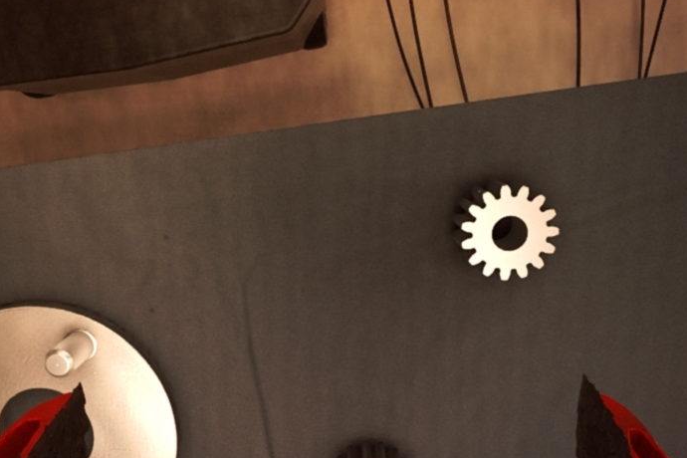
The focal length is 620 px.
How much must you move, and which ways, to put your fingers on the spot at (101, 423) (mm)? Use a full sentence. The move is 112 millimetres to the left, 121 millimetres down and 151 millimetres forward.
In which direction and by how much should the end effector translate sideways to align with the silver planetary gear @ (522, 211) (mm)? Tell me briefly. It's 86 millimetres to the right.
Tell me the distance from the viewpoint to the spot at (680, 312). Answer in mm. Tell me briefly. It's about 296 millimetres away.
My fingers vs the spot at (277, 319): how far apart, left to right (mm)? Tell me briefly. I'd say 22 millimetres to the left.
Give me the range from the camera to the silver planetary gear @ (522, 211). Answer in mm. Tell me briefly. The depth is 264 millimetres.
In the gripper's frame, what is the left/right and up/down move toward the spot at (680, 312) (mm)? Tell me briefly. You'd move 173 millimetres to the right and 60 millimetres down.
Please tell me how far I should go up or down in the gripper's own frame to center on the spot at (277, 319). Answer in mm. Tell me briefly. Go 68 millimetres down.
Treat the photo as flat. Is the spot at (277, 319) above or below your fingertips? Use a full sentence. In the photo, the spot at (277, 319) is above the fingertips.
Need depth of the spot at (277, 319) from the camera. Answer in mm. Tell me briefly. Maybe 307 millimetres.
